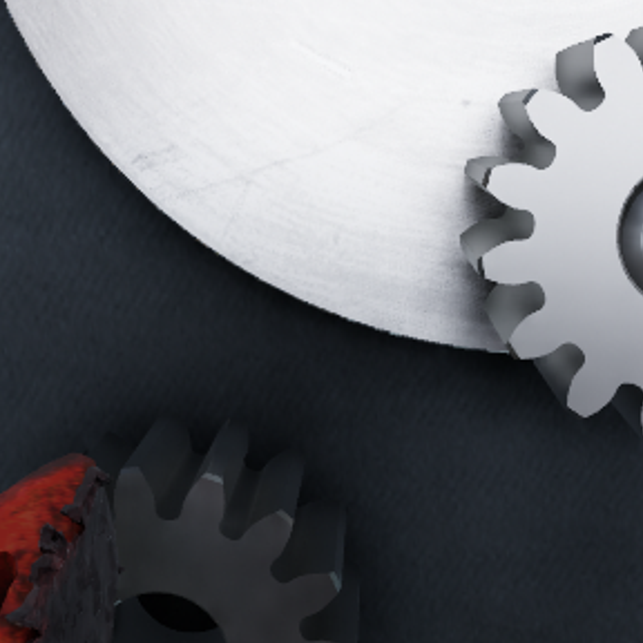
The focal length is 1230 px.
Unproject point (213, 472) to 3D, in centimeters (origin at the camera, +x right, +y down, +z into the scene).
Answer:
(-1.1, 1.6, 13.2)

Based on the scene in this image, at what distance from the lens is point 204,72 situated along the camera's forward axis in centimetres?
14.1

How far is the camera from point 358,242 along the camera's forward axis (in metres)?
0.144

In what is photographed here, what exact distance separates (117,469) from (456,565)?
4.5 centimetres

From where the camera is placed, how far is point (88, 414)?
0.157m

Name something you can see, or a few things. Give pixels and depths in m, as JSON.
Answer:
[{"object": "gear", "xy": [545, 253], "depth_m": 0.118}]

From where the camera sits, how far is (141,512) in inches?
5.19

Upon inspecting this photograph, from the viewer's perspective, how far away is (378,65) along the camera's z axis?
140 mm

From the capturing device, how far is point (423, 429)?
0.509 ft

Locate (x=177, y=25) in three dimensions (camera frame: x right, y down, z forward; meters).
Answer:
(-0.017, -0.034, 0.140)

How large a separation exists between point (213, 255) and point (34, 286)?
0.023 m

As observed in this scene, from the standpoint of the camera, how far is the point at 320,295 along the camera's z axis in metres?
0.145

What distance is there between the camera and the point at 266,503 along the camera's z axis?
136mm
